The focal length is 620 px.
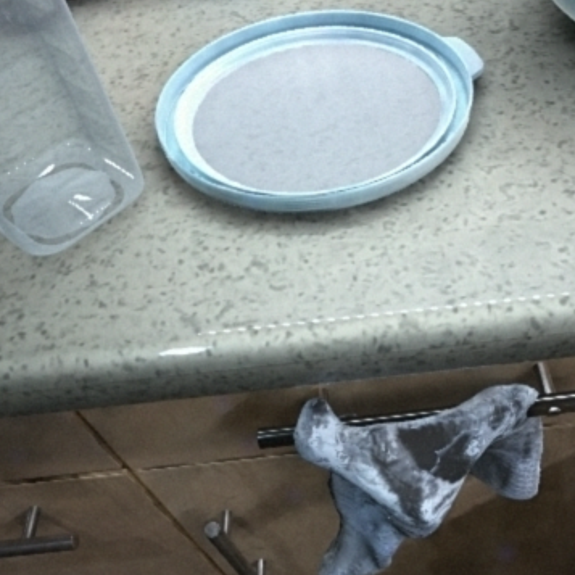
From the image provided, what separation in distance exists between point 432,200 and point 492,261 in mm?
53

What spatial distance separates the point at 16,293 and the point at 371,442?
0.632 feet

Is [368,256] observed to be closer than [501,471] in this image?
Yes

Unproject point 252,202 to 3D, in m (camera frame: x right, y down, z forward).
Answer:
(-0.017, -0.043, 0.333)

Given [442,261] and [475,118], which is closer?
[442,261]

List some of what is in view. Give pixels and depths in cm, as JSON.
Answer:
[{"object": "round lid", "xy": [377, 107], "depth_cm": 38.5}, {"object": "drawer", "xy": [131, 556], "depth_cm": 56.9}, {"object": "grey towel", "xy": [392, 479], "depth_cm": 29.0}]

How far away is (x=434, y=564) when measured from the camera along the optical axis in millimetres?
626

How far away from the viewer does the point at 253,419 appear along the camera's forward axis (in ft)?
1.27

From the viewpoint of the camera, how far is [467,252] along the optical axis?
0.30 metres

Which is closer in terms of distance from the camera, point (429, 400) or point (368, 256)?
point (368, 256)

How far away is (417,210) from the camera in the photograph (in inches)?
12.81

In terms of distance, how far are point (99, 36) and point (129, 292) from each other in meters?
0.26

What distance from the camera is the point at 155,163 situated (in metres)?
0.39

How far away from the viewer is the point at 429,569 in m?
0.64

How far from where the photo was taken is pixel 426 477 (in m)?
0.29

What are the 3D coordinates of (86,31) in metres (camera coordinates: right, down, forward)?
(-0.145, -0.187, 0.506)

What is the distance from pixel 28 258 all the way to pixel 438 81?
0.852 ft

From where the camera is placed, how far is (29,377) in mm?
301
